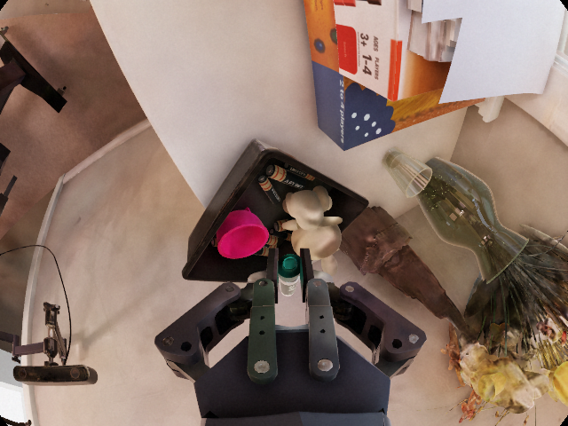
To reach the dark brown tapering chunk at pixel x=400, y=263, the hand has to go right.
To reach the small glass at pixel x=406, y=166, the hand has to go right.
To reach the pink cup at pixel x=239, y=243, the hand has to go left.
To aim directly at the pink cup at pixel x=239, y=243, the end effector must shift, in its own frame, down.
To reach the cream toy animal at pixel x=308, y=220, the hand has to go right.
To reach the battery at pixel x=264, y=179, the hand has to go left.
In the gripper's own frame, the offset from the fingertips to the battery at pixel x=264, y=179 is 2.4 cm left, 3.9 cm up and 8.4 cm forward.
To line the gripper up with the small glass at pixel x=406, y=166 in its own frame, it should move 15.2 cm right and 4.8 cm up.
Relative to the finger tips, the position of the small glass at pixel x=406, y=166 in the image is higher.
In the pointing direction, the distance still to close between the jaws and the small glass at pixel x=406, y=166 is 12.6 cm.
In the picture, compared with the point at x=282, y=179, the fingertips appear lower.
